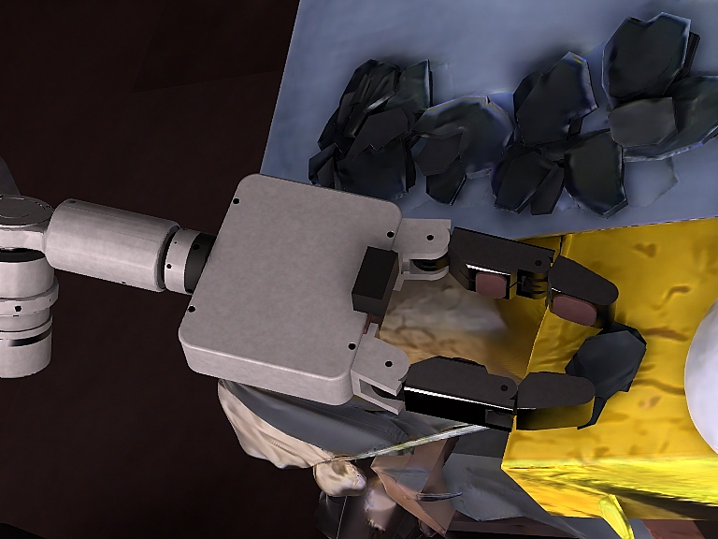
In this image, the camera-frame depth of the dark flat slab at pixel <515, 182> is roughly 46.6 inches.
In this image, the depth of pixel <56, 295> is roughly 45.5 inches.
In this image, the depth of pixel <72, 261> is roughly 43.5 inches.
